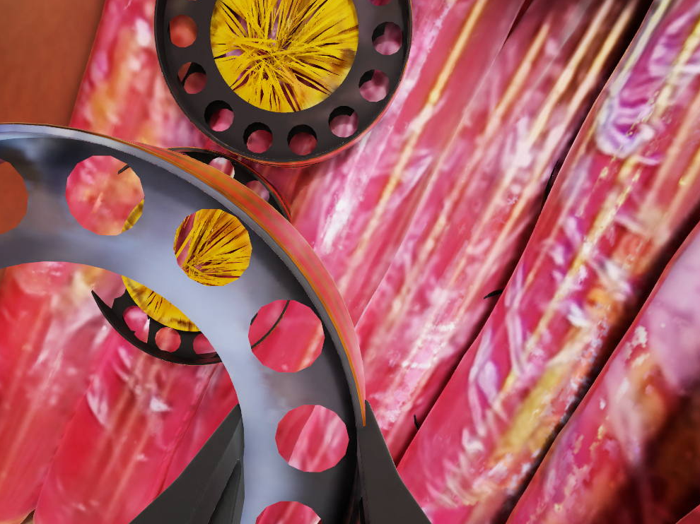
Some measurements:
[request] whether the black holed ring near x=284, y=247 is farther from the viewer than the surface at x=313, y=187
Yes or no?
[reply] No.
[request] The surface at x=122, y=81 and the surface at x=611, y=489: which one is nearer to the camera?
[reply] The surface at x=611, y=489.
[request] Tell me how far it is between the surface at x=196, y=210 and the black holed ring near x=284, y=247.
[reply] ~2.7 cm.
